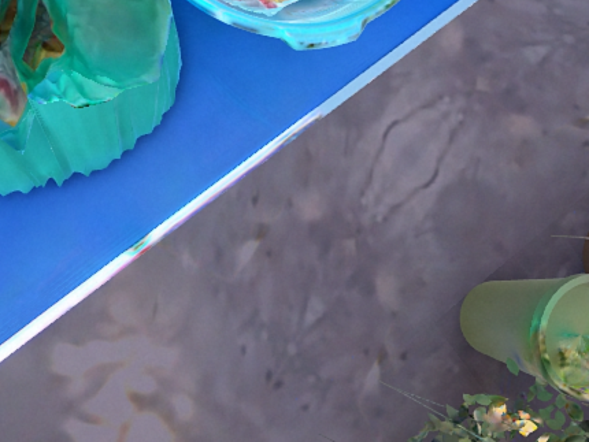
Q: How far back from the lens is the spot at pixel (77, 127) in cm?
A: 61.7
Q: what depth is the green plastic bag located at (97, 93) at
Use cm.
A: 61.1
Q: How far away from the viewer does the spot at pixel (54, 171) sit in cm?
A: 66.0
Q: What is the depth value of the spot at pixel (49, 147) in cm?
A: 63.6
